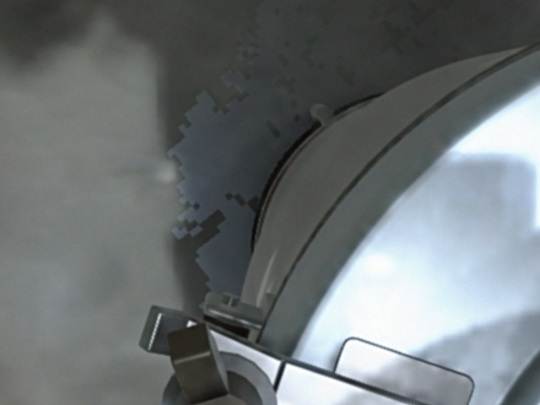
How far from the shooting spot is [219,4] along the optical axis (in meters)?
0.58

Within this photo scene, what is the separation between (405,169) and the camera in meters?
0.17

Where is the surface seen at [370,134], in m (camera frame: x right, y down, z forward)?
(0.027, -0.018, 0.263)

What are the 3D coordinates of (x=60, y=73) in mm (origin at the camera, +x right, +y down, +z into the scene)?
(-127, -79, 583)

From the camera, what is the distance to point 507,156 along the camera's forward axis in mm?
172

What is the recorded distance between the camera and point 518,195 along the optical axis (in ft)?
0.56

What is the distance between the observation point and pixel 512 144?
171 millimetres

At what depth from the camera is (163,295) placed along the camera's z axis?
0.60m

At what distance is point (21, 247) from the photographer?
0.59m

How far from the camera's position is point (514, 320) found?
0.17 meters

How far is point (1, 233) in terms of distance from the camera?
59.1 centimetres

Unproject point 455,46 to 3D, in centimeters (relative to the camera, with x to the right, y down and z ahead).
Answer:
(11.2, -9.5, 59.0)

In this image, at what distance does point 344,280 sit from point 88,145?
1.428ft
